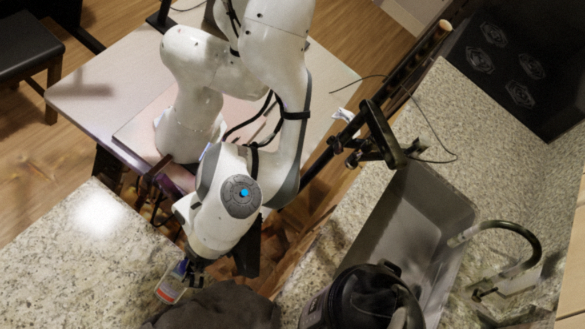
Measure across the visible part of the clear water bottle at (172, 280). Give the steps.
Physical size ≈ 5.9 cm
Endpoints: (163, 274), (186, 289)
Apparent size = √((186 − 163)² + (289 − 274)²) = 27 px
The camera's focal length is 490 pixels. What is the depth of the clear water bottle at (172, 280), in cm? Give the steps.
Distance from the camera = focal length × physical size / apparent size = 490 × 5.9 / 27 = 107.1 cm
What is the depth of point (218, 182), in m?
0.788
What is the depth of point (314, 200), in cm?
258.9
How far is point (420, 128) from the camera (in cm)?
188.0
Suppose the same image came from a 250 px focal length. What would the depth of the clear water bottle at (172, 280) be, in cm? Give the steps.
Distance from the camera = focal length × physical size / apparent size = 250 × 5.9 / 27 = 54.6 cm
